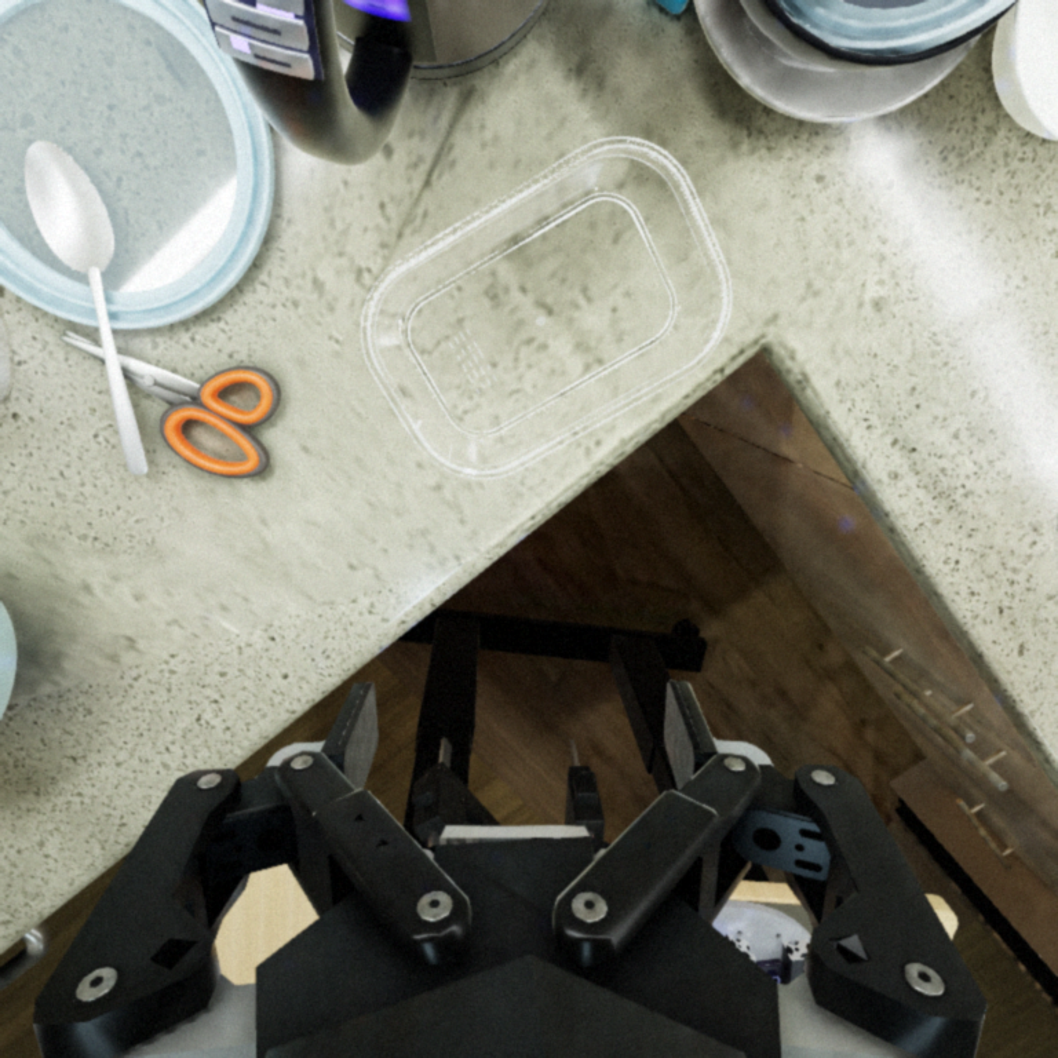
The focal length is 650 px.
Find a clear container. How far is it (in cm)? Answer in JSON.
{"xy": [630, 276], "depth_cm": 39.6}
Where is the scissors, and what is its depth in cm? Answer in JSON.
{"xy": [239, 426], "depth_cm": 40.3}
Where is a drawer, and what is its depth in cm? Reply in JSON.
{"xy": [970, 794], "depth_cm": 125.2}
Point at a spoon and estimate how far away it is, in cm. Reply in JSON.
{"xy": [64, 221], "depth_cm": 36.6}
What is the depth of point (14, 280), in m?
0.373
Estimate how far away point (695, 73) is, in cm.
36.8
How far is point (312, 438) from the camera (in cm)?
41.7
